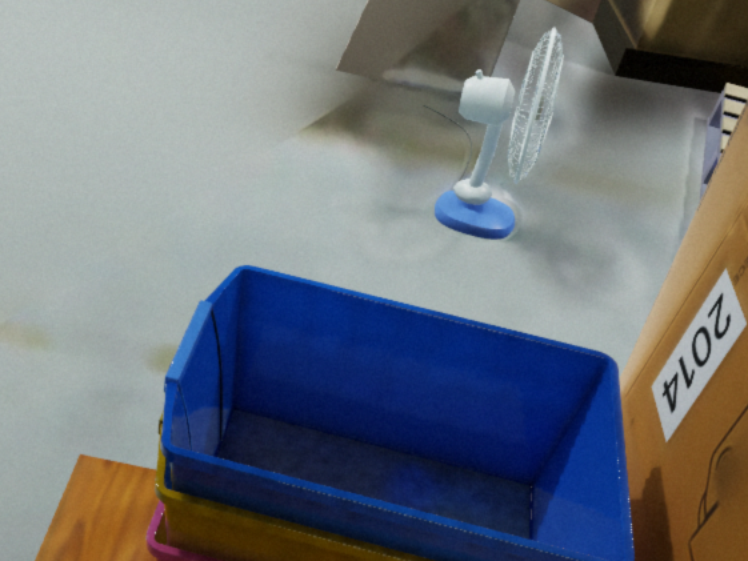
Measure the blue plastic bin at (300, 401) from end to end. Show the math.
Physical size ≈ 33.0 cm
Endpoints: (170, 363), (627, 485)
Size in pixels = √((627 - 170)² + (485 - 363)²) = 473 px
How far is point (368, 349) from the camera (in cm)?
77.7
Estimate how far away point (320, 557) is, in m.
0.66
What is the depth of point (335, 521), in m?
0.63
